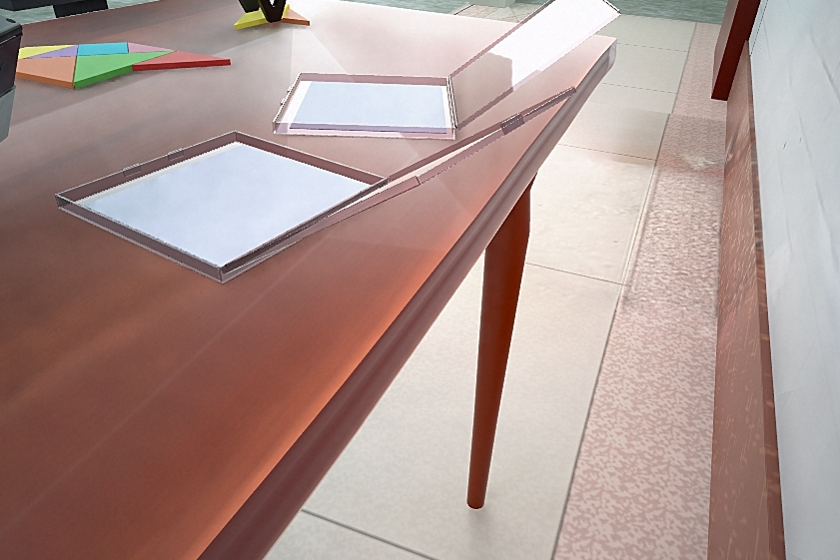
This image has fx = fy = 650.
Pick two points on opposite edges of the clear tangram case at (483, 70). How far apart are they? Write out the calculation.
Real size ≈ 19.1 cm
Edges: (288, 134), (591, 36)
Size in pixels = √((591 - 288)² + (134 - 36)²) = 318 px
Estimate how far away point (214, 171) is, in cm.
35.4
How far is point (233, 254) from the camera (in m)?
0.282
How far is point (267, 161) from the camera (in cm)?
36.8
